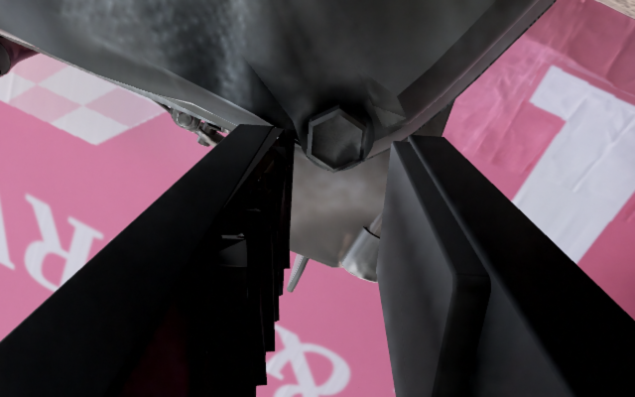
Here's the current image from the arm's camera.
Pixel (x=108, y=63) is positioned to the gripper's left.
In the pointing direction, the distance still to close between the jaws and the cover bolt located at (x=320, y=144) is 6 millimeters.
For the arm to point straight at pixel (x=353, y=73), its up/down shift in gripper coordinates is 23 millimeters up.
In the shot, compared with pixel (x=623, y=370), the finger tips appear higher.
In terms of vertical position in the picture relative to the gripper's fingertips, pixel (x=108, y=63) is further up.
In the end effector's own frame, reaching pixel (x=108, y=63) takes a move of 42 millimeters to the left, 25 millimeters up and 6 millimeters forward.
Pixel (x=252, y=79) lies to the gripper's left.
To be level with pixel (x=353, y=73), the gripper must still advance 7 millimeters.
